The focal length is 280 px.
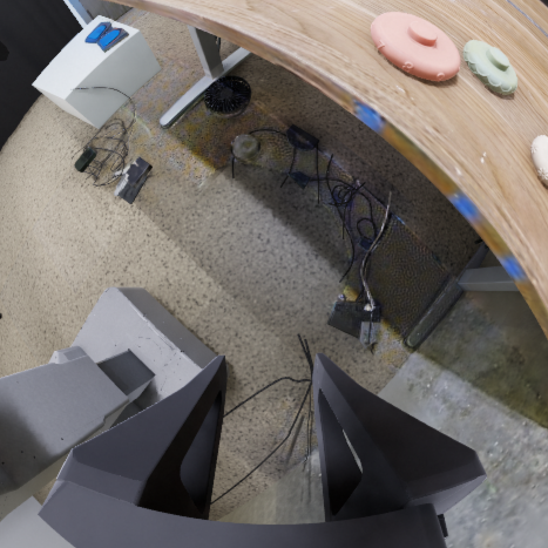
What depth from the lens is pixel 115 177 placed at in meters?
1.070

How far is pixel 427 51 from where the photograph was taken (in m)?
0.150

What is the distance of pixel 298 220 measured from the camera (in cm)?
103.9

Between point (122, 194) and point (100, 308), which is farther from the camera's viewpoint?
point (122, 194)

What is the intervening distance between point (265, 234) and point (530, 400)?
0.996 metres

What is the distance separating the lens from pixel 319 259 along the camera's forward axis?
1.030m

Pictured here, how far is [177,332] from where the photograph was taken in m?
0.872

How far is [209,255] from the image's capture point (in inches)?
41.04

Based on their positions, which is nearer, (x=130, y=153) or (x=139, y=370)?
(x=139, y=370)

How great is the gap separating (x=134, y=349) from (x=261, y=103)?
1102mm

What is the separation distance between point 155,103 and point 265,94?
53.9cm

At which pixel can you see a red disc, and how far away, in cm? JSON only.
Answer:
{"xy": [405, 38], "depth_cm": 15.1}

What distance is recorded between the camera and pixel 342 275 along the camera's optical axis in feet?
3.365

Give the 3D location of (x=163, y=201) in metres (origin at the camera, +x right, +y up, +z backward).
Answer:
(-0.455, 0.301, -1.057)

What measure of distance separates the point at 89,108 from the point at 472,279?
1820 millimetres

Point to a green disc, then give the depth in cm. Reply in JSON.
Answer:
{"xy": [501, 79], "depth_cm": 14.8}

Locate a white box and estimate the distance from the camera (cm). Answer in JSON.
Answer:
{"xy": [122, 58], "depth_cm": 85.3}

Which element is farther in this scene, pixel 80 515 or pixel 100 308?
pixel 100 308

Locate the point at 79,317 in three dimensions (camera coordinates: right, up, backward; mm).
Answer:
(-896, -204, -1048)

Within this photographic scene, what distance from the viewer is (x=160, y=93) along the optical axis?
1085 millimetres
